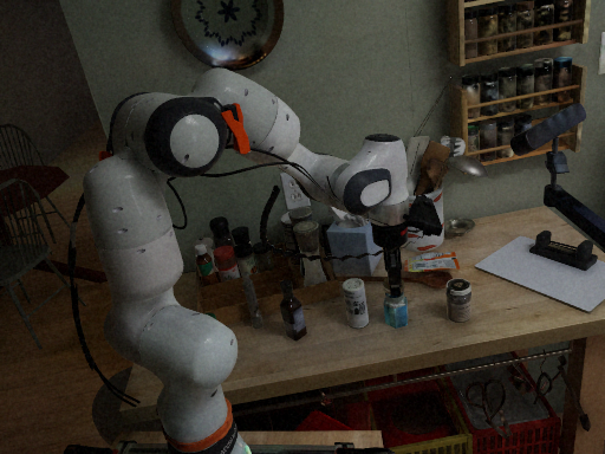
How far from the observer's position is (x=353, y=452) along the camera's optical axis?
3.119ft

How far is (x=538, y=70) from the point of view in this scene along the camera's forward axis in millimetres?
1326

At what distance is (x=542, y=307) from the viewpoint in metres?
1.16

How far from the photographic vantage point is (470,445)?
1.33m

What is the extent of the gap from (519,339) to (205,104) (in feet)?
2.73

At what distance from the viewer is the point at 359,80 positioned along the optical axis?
4.459 feet

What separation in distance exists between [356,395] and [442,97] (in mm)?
1003

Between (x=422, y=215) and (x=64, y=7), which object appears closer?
(x=422, y=215)

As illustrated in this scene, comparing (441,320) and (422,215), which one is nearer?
(422,215)

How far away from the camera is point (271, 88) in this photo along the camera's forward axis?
4.421 feet

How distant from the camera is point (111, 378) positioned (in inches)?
64.71

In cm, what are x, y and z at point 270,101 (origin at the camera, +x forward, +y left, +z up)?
(78.0, 4.9, 19.0)

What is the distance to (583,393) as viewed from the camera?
125.5cm

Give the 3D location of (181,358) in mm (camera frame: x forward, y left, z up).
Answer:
(731, 172, -187)

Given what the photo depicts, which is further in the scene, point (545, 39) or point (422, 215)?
point (545, 39)

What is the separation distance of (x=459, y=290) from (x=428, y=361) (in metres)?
0.17

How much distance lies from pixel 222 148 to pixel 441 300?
75.7 cm
